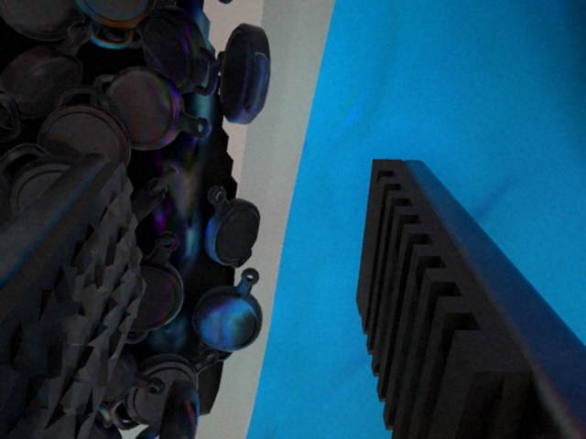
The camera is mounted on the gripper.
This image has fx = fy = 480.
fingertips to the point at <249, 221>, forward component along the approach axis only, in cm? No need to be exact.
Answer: about 10 centimetres
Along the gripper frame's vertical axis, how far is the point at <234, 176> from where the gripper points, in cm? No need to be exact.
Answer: down by 4 centimetres
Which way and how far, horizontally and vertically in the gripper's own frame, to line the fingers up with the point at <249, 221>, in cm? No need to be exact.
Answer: left by 1 centimetre and down by 5 centimetres
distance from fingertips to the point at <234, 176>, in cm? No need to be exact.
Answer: about 12 centimetres
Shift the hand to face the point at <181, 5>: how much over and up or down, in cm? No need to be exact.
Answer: left by 3 centimetres and up by 2 centimetres
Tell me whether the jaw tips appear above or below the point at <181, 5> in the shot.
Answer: below
